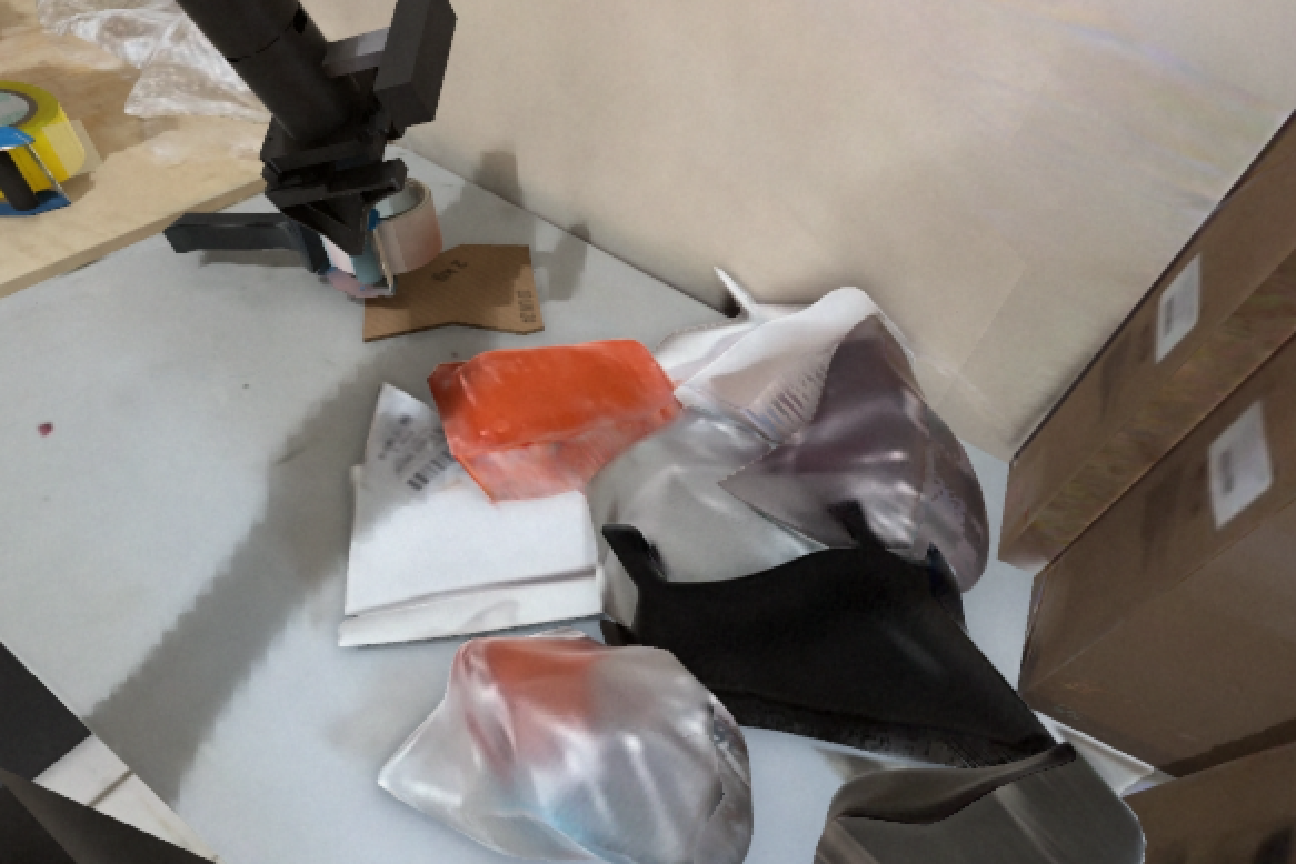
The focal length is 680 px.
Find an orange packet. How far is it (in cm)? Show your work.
Position in the image: (507, 394)
Edge pixels: (444, 432), (680, 410)
Apparent size = √((680 − 444)² + (432 − 410)²) = 237 px
Real size ≈ 17.4 cm
Distance = focal length × real size ÷ apparent size = 680 × 17.4 ÷ 237 = 49.9 cm
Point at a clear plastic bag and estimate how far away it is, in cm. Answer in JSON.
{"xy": [676, 769], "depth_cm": 33.4}
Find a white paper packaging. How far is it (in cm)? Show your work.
Position in the image: (416, 589)
Edge pixels: (351, 515), (586, 497)
Apparent size = √((586 − 351)² + (515 − 497)²) = 236 px
Real size ≈ 16.5 cm
Distance = focal length × real size ÷ apparent size = 680 × 16.5 ÷ 236 = 47.5 cm
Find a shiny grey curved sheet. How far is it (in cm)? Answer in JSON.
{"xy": [1023, 849], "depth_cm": 28.0}
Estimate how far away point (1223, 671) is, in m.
0.366
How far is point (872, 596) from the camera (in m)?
0.433
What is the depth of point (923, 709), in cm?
42.0
